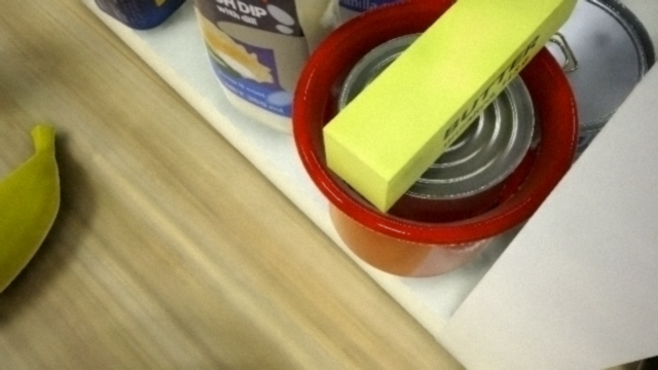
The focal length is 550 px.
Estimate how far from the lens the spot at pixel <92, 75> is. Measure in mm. 342
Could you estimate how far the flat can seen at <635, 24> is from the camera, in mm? 250
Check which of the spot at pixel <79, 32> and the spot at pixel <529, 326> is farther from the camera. spot at pixel <79, 32>
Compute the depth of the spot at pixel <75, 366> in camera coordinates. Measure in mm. 270
